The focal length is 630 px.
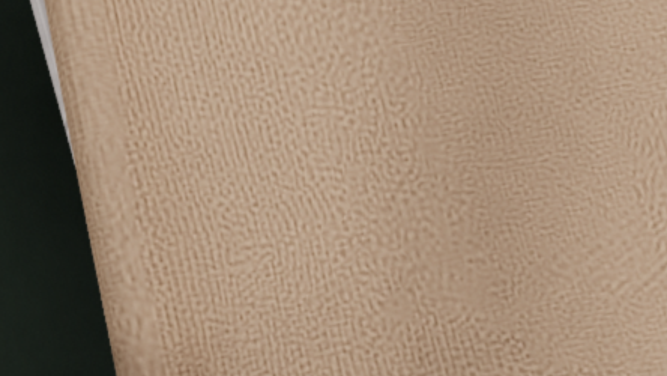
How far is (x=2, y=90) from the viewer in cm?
61.7

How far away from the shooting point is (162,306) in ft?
0.510

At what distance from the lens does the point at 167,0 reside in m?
0.177

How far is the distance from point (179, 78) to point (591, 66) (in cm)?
11.8

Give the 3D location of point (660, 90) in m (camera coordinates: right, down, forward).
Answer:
(0.091, -0.027, 0.203)

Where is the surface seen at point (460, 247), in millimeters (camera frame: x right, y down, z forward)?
(34, 17, 183)

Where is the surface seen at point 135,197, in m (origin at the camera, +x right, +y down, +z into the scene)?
(-0.051, 0.003, 0.158)

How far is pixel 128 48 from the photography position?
168 mm

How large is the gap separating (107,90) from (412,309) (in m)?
0.100

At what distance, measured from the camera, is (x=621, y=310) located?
18.8 centimetres

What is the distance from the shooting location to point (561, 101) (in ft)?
0.646

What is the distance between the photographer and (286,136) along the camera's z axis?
0.584 feet

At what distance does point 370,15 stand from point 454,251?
0.232 feet

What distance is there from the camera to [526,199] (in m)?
0.190

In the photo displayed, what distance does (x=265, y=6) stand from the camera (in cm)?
18.3
